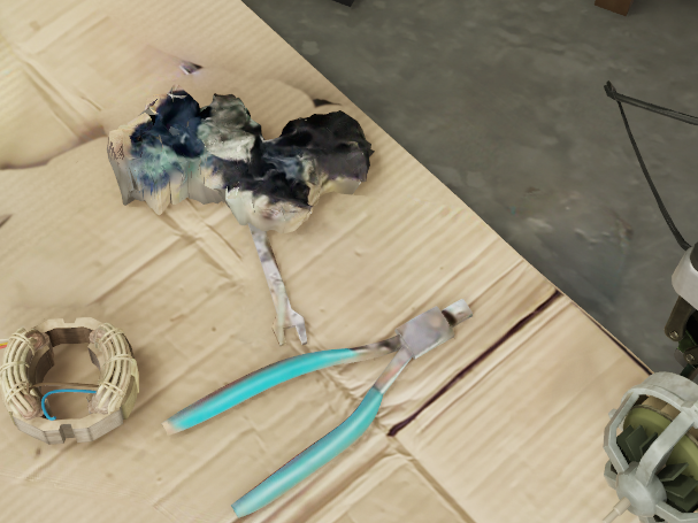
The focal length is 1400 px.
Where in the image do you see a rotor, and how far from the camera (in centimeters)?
[673, 482], 94.5 centimeters

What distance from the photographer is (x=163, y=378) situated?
1.053m

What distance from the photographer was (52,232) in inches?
43.84

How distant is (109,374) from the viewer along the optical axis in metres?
0.983

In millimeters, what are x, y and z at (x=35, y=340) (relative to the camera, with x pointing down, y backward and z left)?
(57, -1002, 225)

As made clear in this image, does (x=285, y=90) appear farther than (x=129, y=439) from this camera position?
Yes

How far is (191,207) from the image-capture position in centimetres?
112.6

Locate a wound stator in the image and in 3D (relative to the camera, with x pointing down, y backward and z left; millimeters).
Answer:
(20,353), at (65, -990, 233)

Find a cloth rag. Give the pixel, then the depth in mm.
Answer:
[303,164], 1093 mm

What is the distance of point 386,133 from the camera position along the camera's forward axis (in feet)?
3.810

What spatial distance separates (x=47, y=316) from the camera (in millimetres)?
1078

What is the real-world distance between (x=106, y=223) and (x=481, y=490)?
365mm

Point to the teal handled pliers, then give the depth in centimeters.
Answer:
(405,340), 105.9 centimeters

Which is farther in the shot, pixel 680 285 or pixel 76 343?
pixel 76 343

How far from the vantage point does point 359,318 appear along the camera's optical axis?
3.537 feet

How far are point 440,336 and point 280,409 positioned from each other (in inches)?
5.28

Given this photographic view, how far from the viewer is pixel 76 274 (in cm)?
109.6

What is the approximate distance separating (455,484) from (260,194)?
0.876ft

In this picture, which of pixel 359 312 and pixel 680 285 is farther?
pixel 359 312

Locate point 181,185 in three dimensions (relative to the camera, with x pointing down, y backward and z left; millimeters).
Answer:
(-60, -1102, 133)

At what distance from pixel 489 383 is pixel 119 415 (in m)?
0.276

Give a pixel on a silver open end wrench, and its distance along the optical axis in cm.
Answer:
[261, 239], 110.5 cm
